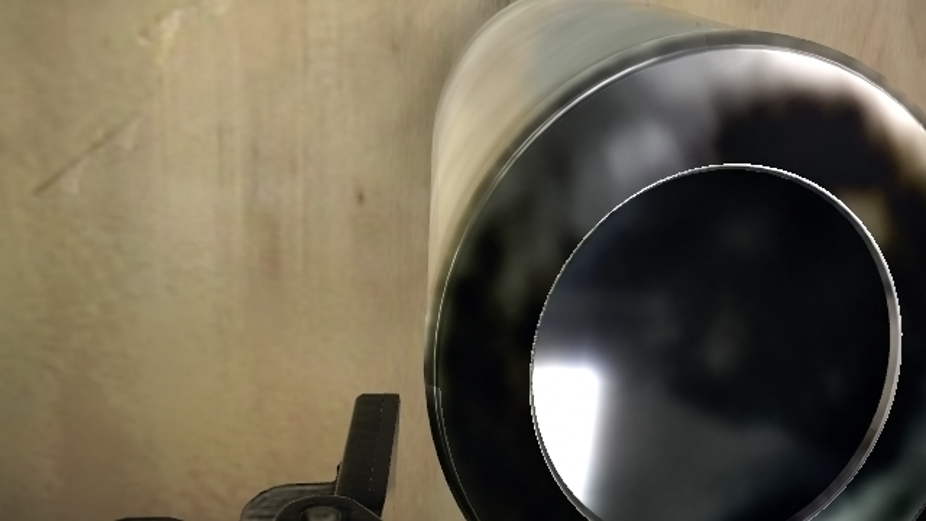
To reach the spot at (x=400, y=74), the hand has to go left.
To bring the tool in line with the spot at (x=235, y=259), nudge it left.
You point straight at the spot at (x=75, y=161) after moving 0.15 metres left and 0.02 metres up.
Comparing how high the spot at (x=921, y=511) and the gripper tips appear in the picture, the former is lower.
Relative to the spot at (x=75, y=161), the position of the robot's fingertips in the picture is lower.
